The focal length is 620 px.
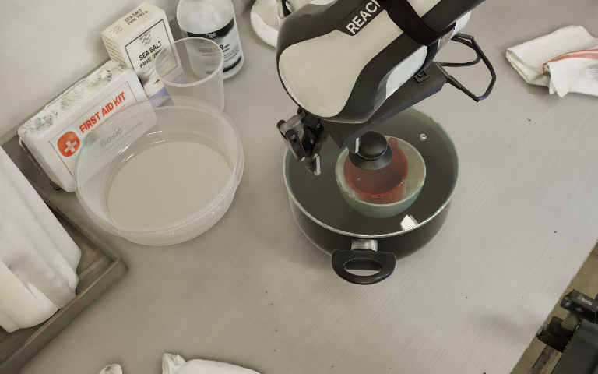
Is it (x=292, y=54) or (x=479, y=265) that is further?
(x=479, y=265)

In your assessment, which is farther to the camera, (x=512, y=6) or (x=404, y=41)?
(x=512, y=6)

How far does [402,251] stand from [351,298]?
0.328 ft

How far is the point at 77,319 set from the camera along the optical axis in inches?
35.28

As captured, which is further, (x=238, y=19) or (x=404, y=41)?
(x=238, y=19)

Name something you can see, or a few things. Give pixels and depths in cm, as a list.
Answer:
- clear plastic container (177, 62): 109.4 cm
- clear bowl (136, 164): 103.2 cm
- white cloth (570, 61): 102.9 cm
- black pot (397, 249): 84.9 cm

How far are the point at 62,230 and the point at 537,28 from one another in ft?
2.987

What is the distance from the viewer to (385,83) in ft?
1.512

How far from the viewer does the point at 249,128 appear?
108.7cm

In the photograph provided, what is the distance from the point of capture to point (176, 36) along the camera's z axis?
1.154 m

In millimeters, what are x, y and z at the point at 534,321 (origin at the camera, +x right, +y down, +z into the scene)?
(315, 180, 837)

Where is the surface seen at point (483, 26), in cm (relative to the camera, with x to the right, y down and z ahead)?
(35.1, -30.5, 119.1)

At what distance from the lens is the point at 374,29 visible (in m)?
0.411

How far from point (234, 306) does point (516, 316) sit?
38.7 centimetres

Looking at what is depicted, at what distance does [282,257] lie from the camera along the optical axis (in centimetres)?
92.8

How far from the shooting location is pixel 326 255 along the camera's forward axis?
36.36 inches

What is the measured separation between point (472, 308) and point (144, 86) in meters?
0.646

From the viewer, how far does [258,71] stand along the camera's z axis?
46.11 inches
